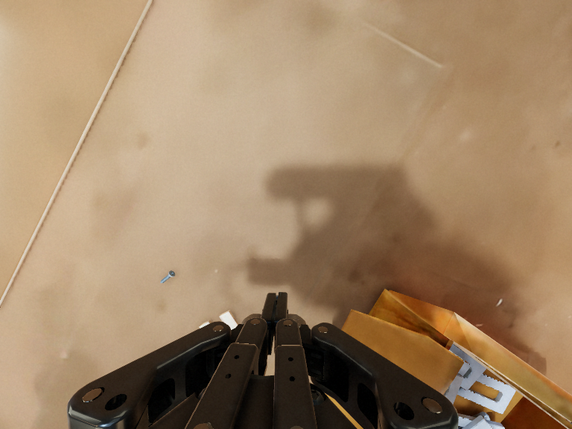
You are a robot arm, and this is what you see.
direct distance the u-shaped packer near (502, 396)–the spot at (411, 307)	159 mm
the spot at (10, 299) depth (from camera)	225 mm
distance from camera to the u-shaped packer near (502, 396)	205 mm
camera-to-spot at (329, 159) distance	204 mm
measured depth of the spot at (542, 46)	191 mm
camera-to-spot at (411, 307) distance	166 mm
